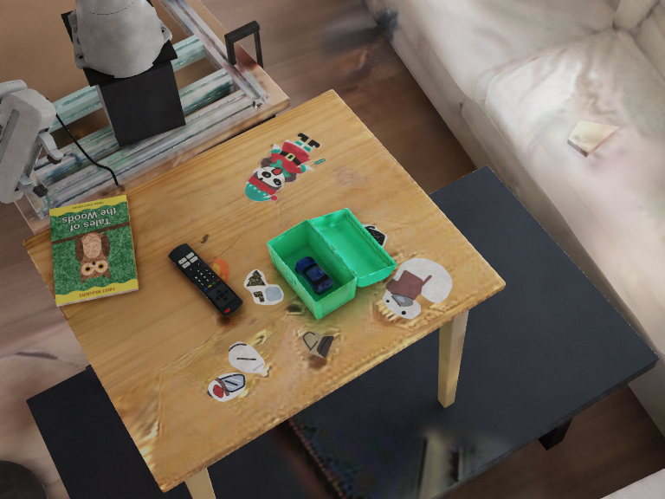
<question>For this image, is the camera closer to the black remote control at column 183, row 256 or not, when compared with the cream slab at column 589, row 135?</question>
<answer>Yes.</answer>
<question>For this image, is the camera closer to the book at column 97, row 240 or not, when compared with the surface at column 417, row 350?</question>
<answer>Yes.</answer>
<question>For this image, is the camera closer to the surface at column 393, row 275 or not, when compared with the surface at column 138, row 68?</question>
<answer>Yes.</answer>
